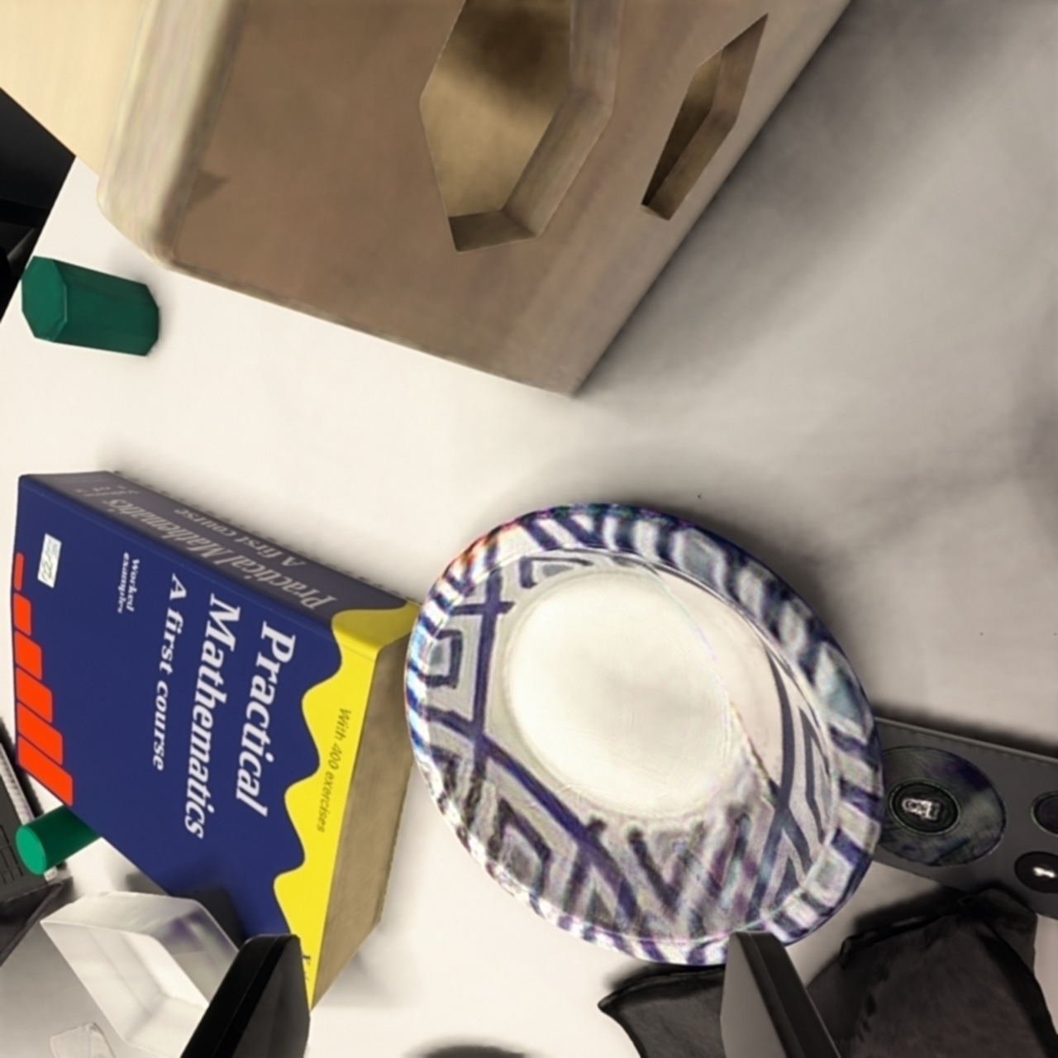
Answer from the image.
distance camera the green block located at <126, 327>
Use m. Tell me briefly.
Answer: The camera is separated from the green block located at <126, 327> by 0.243 meters.
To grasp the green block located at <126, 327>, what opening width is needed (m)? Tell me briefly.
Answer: The span of the green block located at <126, 327> from edge to edge is 0.037 meters.
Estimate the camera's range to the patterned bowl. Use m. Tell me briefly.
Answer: From the viewpoint of this photo, the patterned bowl is 0.194 meters away.
